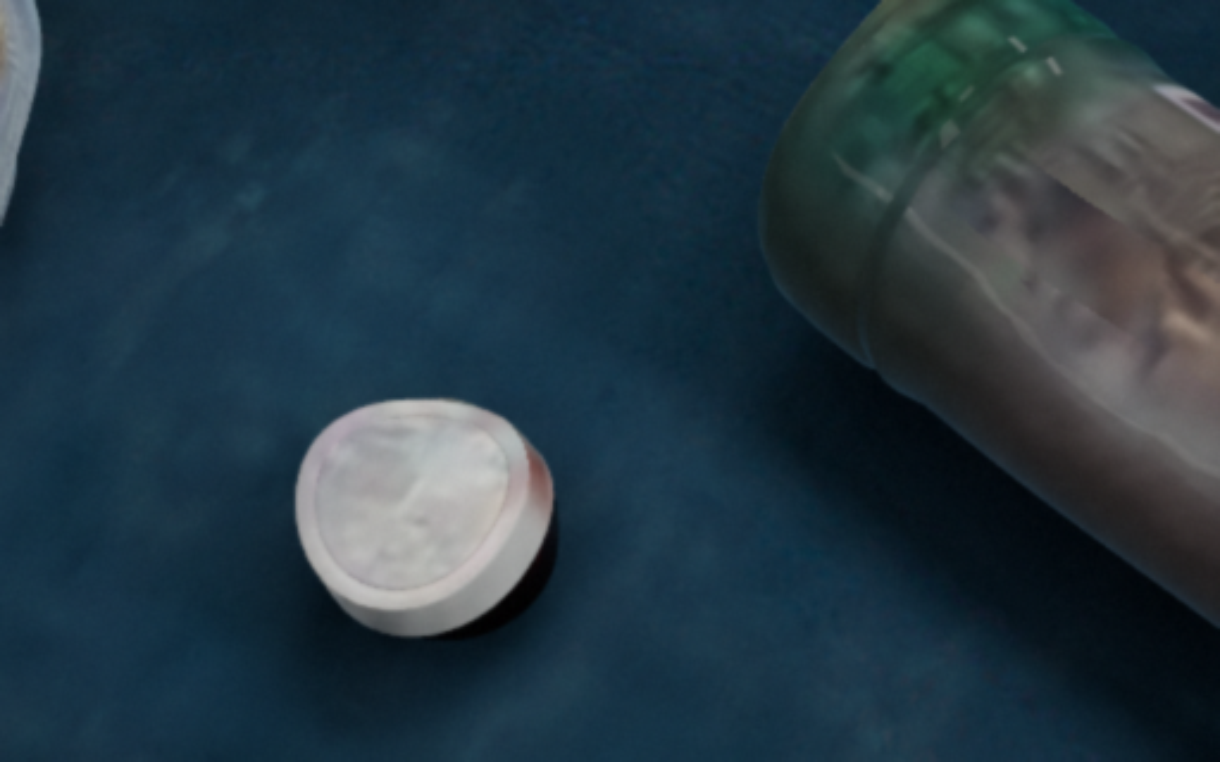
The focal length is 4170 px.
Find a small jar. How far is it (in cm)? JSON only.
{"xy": [434, 560], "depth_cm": 62.3}
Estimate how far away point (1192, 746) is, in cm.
61.1
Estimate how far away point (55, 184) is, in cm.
71.9
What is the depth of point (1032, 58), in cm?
60.8
